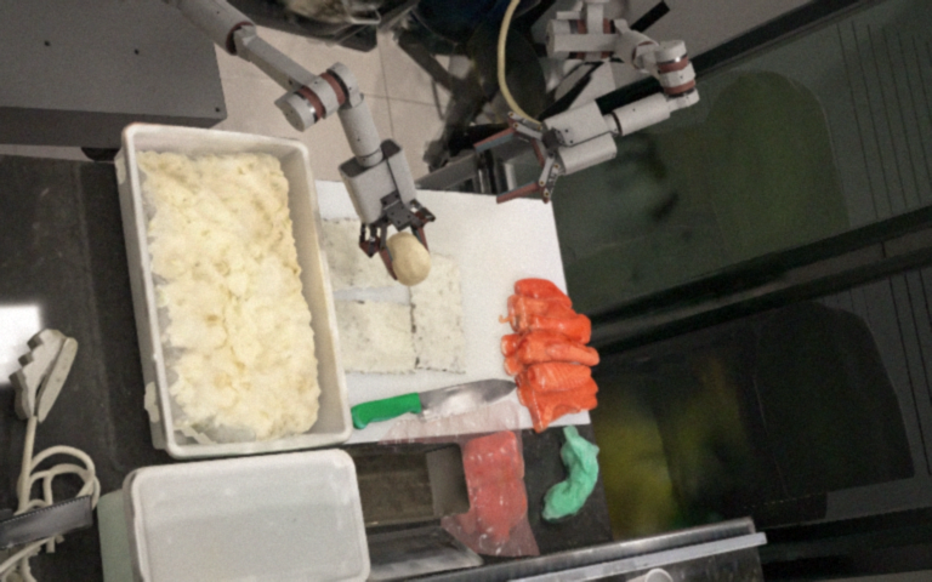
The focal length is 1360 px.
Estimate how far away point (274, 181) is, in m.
1.916
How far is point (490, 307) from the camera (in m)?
2.229
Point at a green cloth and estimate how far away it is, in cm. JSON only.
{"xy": [580, 479], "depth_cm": 221.7}
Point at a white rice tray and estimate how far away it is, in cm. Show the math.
Position in the image: (325, 353)
Opposite edges: (210, 129), (255, 453)
Span in pixels = √((255 - 210)² + (453 - 129)²) = 327 px
Real span ≈ 44.1 cm
Distance from the camera = focal length × real span / span in pixels = 1360 × 44.1 / 327 = 183.4 cm
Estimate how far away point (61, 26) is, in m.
2.524
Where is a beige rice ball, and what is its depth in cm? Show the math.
Position in the image: (408, 257)
Opposite edges: (392, 262), (428, 252)
Span in pixels = √((428 - 392)² + (262 - 252)²) = 37 px
Real span ≈ 5.3 cm
Distance from the camera = focal length × real span / span in pixels = 1360 × 5.3 / 37 = 194.8 cm
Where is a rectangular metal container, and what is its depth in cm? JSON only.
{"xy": [456, 491], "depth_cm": 200.0}
